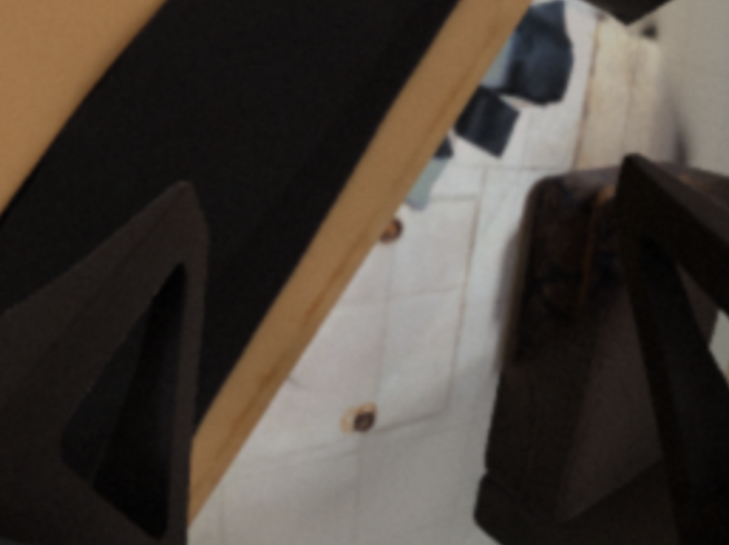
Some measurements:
Measured from the camera, is point 1,129 farther than the black scrap at 477,126? no
Distance of point 126,237 from the lens? [centimeters] It's roughly 9 centimetres from the lens.
Is point 180,464 nearer the camera than point 585,285, or is it the reverse? The nearer one is point 180,464.
